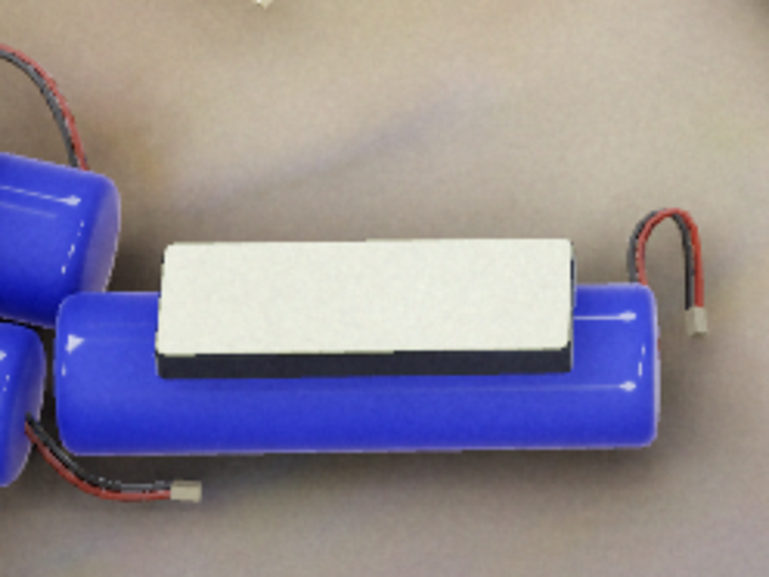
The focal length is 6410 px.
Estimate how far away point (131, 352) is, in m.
0.68
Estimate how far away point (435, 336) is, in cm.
67.6
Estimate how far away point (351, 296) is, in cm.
68.0
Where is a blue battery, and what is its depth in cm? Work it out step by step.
Position in the image: (116, 361)
Endpoints: (56, 413), (706, 319)
Size in the image = √((706 − 56)² + (413 − 319)²) = 657 px
Physical size ≈ 7.2 cm
Distance = focal length × physical size ÷ size in the image = 6410 × 7.2 ÷ 657 = 70.2 cm
